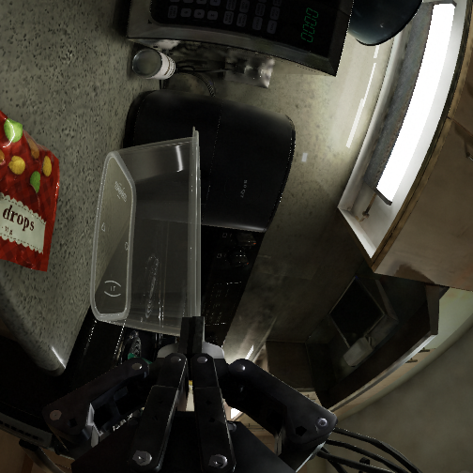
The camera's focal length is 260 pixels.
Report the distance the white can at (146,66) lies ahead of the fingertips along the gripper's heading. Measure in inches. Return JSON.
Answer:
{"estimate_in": 10.2}
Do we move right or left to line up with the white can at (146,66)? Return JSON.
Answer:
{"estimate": "left"}
